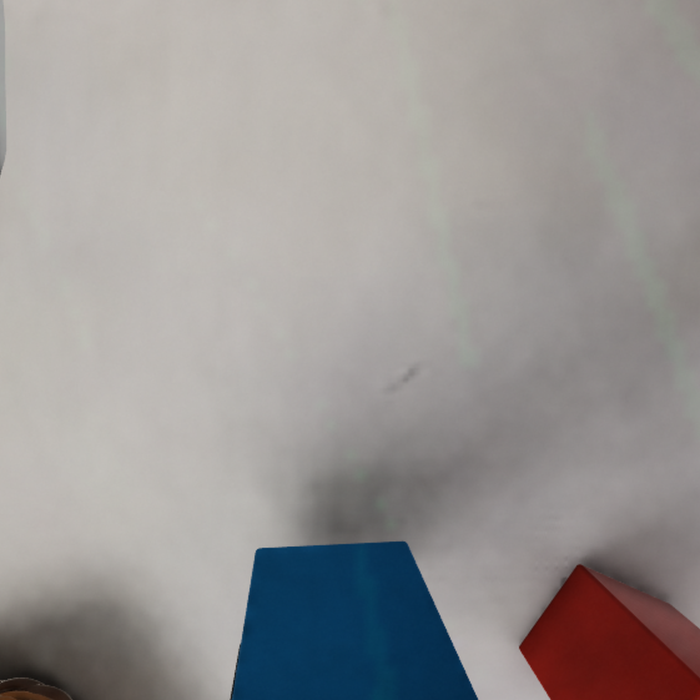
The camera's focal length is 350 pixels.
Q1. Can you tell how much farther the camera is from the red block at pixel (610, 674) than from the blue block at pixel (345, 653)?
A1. The depth offset of the red block at pixel (610, 674) relative to the blue block at pixel (345, 653) is 0.061 meters.

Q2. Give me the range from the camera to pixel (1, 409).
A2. The range from the camera to pixel (1, 409) is 0.116 meters.

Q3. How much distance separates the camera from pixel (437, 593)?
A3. The distance from the camera to pixel (437, 593) is 0.158 meters.

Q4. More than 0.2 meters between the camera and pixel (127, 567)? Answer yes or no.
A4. No

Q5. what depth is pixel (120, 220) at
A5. The z-distance from the camera to pixel (120, 220) is 0.114 meters.

